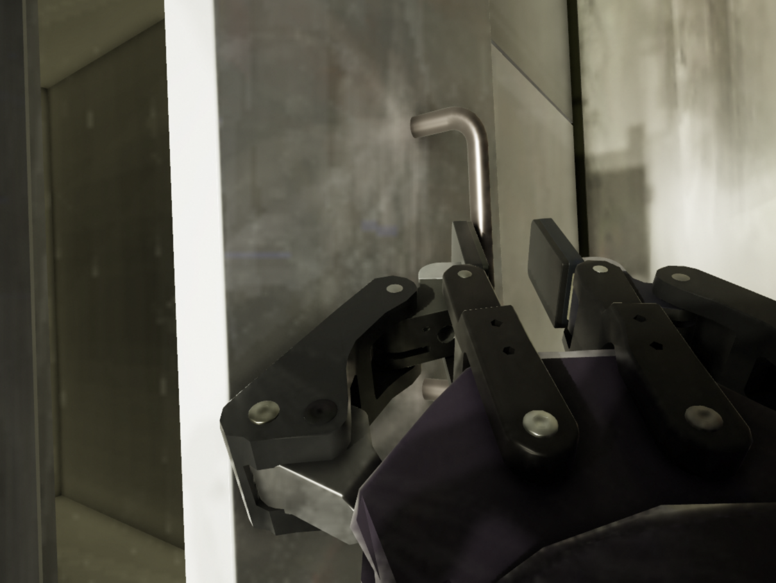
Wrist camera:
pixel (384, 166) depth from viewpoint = 0.163 meters
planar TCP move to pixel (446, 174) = Left by 0.016 meters / up by 0.014 meters
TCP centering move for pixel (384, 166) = Left by 0.040 meters / up by 0.027 meters
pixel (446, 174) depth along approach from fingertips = 0.042 meters
